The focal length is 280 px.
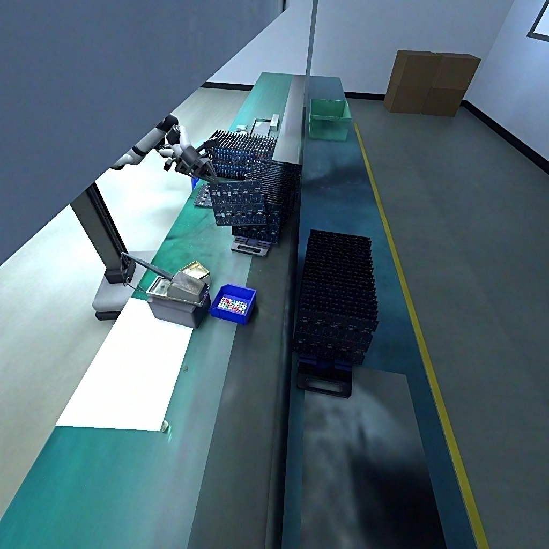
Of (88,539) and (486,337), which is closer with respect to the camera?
(88,539)

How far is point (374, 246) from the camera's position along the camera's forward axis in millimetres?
1168

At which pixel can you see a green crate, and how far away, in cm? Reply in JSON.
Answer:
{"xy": [332, 121], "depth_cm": 186.9}

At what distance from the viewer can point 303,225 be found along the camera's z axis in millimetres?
1249

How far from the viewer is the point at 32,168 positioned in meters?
0.235

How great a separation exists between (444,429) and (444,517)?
95.1 centimetres

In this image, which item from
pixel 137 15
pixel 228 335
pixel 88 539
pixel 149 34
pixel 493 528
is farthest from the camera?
pixel 493 528

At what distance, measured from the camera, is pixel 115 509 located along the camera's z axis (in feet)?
1.847

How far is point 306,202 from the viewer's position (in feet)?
4.547

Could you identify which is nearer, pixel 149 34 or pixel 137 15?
pixel 137 15

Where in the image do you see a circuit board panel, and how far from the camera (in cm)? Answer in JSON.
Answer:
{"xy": [250, 220], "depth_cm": 105.4}

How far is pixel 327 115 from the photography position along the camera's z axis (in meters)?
2.185

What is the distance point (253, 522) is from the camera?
1.828 feet

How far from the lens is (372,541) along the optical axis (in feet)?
1.788

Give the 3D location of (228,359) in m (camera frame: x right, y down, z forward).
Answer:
(-0.132, 0.245, 0.795)

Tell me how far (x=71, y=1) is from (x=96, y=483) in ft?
2.624

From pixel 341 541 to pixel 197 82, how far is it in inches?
38.38

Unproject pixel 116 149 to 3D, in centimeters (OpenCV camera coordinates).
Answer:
(-19.5, -15.4, 34.0)

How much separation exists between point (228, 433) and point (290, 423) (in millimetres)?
153
